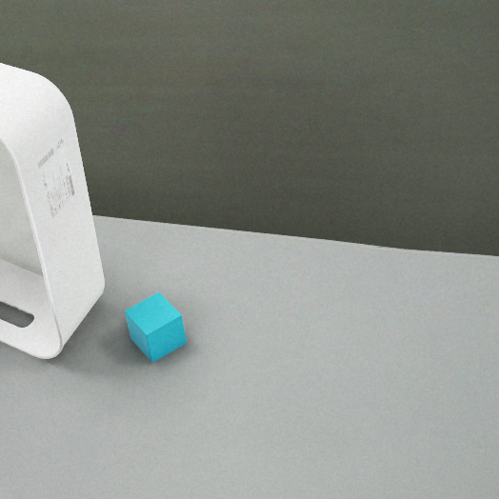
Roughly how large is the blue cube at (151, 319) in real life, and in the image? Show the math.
Physical span: about 5.5 cm
Opposite edges: (141, 301), (171, 352)
Span in the image = sqrt((171 - 141)^2 + (352 - 301)^2) = 59 px
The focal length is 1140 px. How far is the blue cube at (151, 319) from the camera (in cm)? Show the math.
Depth = focal length * physical span / span in the image = 1140 * 5.5 / 59 = 106.3 cm
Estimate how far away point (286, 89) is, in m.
1.876
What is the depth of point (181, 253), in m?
1.184
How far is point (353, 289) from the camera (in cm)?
110.4
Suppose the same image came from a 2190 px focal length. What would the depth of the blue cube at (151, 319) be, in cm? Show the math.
Depth = focal length * physical span / span in the image = 2190 * 5.5 / 59 = 204.2 cm
